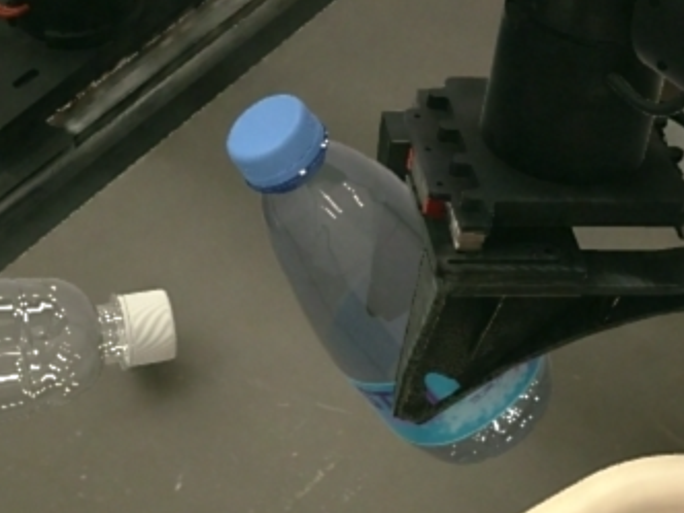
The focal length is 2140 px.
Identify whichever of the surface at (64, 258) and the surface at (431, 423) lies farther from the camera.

surface at (64, 258)

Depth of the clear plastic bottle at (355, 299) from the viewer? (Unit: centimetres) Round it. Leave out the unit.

73

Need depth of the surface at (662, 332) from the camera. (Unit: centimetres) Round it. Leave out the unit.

96

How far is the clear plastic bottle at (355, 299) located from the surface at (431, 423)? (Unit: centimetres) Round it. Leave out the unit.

6

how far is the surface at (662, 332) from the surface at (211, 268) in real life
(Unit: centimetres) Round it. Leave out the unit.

20

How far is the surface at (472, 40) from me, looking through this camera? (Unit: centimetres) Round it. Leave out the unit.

109

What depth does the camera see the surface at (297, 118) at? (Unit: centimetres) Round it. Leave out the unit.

70

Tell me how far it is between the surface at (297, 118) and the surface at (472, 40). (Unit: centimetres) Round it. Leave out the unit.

40

